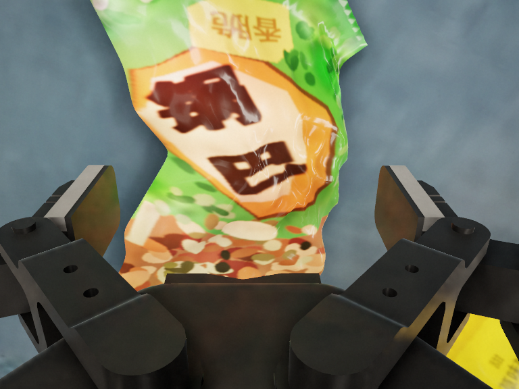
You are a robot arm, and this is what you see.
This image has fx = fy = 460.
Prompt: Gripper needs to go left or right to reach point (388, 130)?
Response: right

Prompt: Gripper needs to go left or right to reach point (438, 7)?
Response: right

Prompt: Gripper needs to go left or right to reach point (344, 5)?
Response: right

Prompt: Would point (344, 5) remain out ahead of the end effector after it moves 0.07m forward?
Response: no

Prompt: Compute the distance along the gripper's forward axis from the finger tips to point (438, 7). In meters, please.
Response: roughly 0.053m

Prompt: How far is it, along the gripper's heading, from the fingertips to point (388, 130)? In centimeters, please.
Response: roughly 5.3cm

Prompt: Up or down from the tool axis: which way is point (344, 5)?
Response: up

